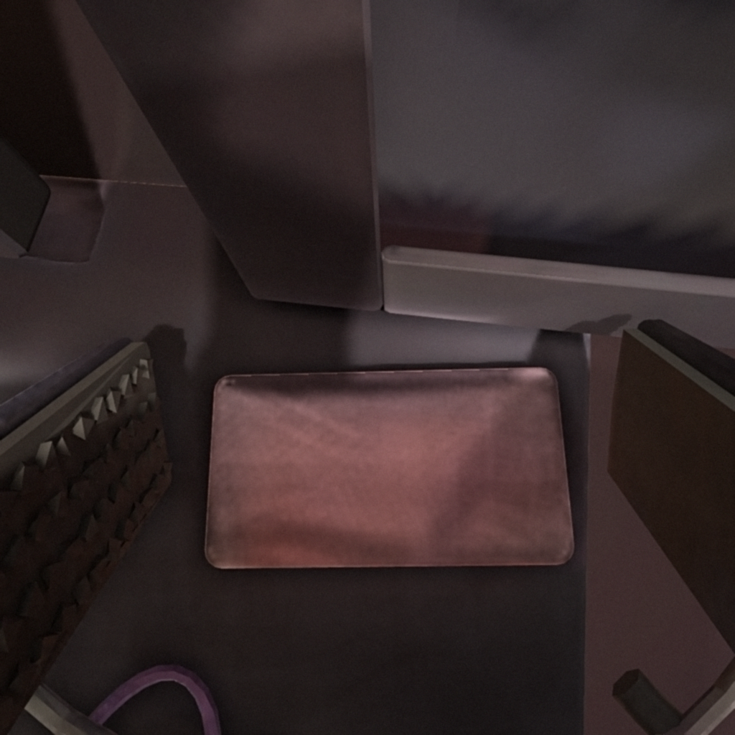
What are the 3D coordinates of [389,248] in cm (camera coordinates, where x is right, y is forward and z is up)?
(0.3, 8.8, 1.8)

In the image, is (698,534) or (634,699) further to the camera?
(634,699)

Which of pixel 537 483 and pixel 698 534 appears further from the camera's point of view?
pixel 537 483

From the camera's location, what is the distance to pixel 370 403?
0.10 m

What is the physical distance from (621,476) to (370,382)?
0.04 m

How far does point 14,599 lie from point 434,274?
0.07m

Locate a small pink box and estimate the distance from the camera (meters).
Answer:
(310, 484), 0.099 meters

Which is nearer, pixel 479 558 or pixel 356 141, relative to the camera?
pixel 356 141

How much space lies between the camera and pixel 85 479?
6.9 cm

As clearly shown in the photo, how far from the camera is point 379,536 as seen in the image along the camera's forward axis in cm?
9.6

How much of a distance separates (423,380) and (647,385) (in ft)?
0.12

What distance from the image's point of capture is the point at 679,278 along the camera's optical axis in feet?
0.28

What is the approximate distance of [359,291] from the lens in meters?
0.10

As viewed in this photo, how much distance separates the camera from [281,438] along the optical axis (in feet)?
0.33

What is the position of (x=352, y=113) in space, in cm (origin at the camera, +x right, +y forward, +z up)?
(-0.1, 5.7, 2.5)

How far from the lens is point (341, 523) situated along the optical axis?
97 mm

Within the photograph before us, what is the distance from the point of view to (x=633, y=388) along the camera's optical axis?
0.08 metres

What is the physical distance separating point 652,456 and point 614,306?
0.03 meters
